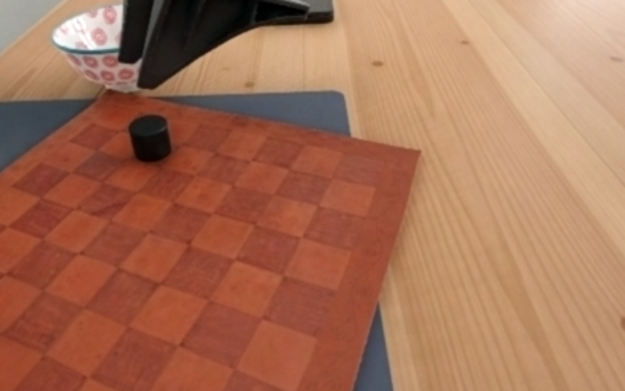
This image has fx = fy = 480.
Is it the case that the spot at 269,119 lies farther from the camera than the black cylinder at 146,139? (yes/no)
yes
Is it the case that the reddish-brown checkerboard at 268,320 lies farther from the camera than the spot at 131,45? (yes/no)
no
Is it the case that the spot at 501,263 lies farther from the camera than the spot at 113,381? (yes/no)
yes
